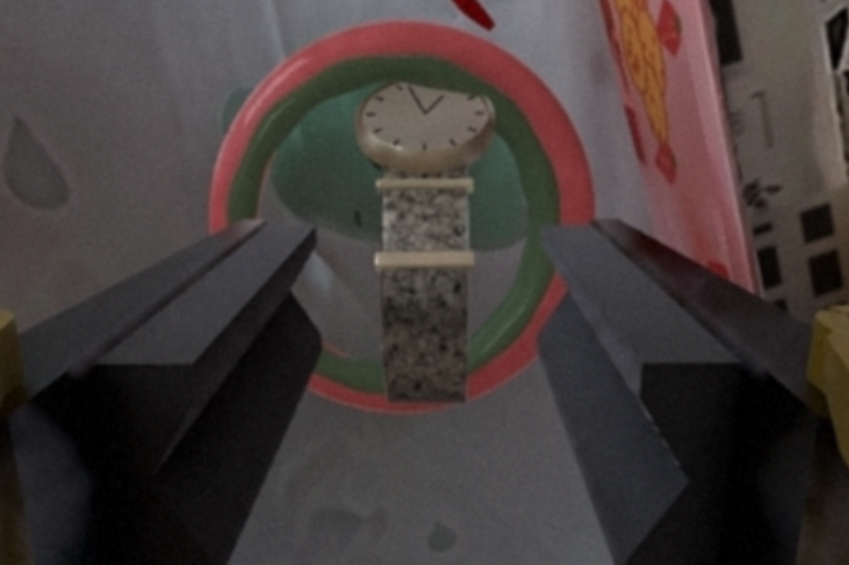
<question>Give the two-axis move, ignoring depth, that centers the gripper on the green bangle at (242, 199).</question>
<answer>left: 3.6 centimeters, then up: 0.9 centimeters</answer>
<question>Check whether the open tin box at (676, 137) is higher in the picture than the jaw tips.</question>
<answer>yes</answer>
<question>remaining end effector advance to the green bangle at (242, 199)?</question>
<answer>3.4 centimeters</answer>
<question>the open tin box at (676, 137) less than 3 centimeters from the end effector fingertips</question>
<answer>no</answer>
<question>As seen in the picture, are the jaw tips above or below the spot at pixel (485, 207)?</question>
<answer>below</answer>
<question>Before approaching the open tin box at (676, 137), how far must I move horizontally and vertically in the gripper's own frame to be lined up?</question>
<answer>right: 5.1 centimeters, then up: 2.0 centimeters</answer>
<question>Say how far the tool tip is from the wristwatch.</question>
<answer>2.2 centimeters</answer>
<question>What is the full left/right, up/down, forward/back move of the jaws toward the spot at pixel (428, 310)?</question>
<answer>left: 0.0 centimeters, then down: 0.9 centimeters, then forward: 2.0 centimeters</answer>
